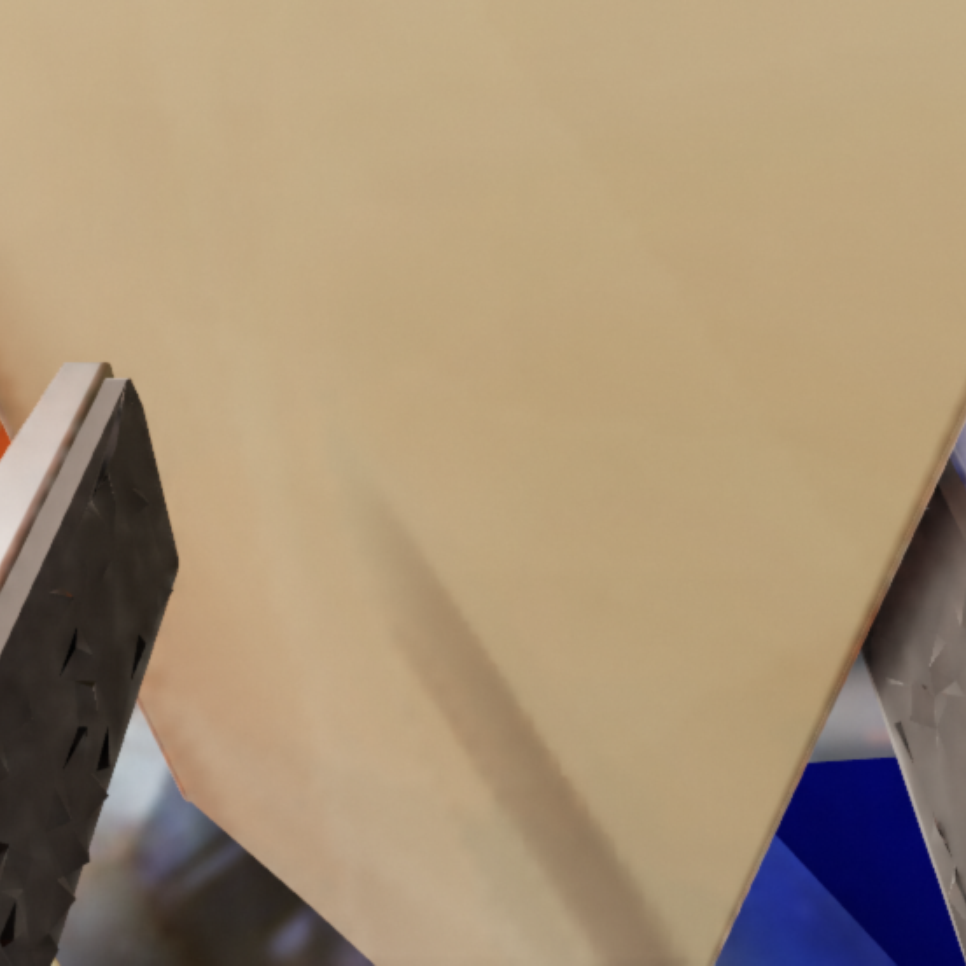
gripper tip distance to the spot at <308, 459> (mm): 44
remaining stroke from fingertips to the spot at <350, 193> (mm): 14
sideways alignment to the spot at <350, 193> (mm): 14 left
